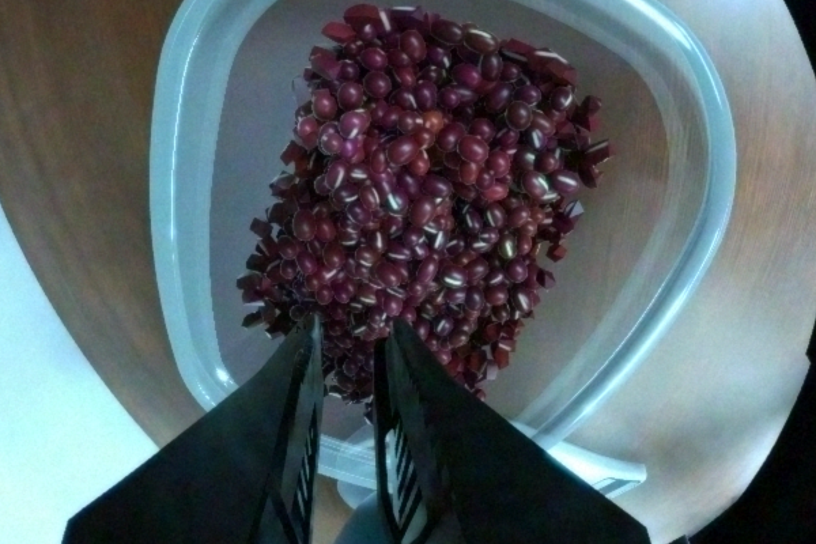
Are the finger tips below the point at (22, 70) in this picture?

Yes.

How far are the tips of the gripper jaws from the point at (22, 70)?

Around 24.6 centimeters.

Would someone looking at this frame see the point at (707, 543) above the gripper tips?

No.

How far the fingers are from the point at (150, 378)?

Around 26.3 centimeters.

